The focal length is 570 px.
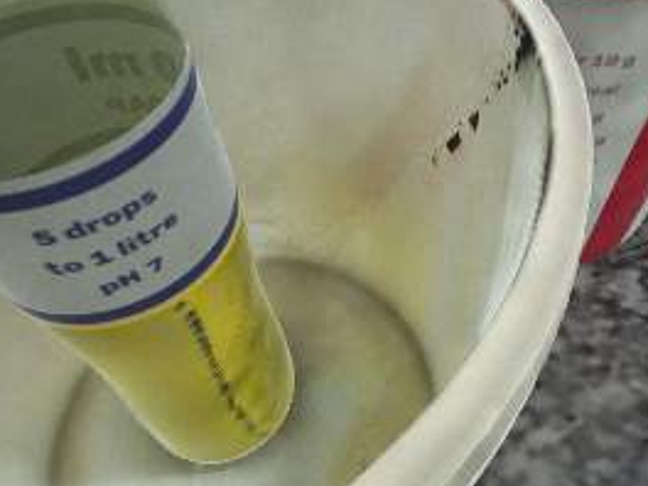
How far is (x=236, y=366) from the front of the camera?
179mm

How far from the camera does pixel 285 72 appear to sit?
19.2 cm

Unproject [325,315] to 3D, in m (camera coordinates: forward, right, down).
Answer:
(0.261, 0.003, 0.031)

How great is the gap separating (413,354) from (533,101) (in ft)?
0.54

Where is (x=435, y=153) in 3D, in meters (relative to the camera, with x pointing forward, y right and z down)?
(0.161, 0.034, -0.027)

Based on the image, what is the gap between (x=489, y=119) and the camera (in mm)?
123

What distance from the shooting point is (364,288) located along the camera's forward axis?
0.27 m

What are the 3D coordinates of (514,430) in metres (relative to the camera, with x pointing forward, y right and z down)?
(0.226, 0.077, 0.074)

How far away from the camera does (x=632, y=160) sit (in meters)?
0.20

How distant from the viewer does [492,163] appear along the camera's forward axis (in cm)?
12.4

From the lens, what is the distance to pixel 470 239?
0.15 meters

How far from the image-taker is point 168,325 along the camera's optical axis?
0.14 m

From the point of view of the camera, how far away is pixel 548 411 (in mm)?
229
